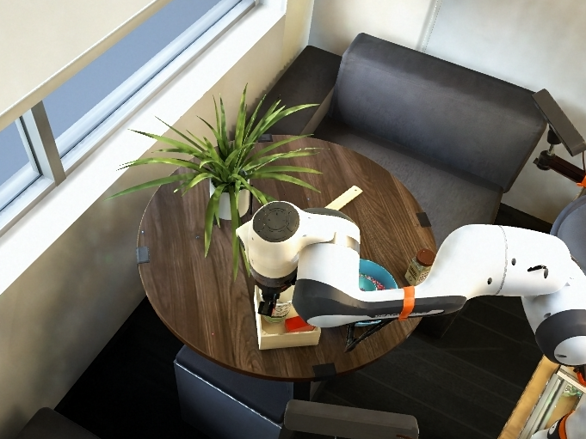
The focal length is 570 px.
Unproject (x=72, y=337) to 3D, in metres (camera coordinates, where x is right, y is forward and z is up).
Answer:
(-0.771, 1.973, -0.413)

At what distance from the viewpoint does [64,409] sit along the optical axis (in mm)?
2133

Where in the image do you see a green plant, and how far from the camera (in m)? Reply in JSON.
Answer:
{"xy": [225, 194], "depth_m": 1.371}

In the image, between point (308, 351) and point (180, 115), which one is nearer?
point (308, 351)

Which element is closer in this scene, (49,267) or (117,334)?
(49,267)

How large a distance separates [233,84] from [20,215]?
1011mm

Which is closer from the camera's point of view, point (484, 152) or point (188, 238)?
point (188, 238)

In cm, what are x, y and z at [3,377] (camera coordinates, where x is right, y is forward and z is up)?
(-86.9, 168.5, -47.4)

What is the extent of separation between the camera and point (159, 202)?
149.2cm

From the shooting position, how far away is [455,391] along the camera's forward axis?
7.704ft

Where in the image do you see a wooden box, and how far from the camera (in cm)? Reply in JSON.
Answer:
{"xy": [274, 338], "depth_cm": 122.1}

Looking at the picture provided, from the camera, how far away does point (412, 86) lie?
2.44 metres

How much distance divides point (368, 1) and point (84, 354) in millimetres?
1950

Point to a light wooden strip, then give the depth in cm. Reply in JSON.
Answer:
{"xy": [353, 192], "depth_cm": 157.3}

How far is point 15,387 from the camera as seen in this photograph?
1.77 metres

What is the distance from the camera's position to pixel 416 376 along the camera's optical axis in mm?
2369

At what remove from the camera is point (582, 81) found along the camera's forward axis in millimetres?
2401

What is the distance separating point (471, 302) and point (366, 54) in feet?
4.02

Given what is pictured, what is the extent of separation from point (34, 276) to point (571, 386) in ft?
4.88

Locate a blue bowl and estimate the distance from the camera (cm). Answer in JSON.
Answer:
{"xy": [370, 269], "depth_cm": 135.6}

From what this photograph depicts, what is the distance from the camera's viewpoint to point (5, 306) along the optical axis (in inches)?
60.94
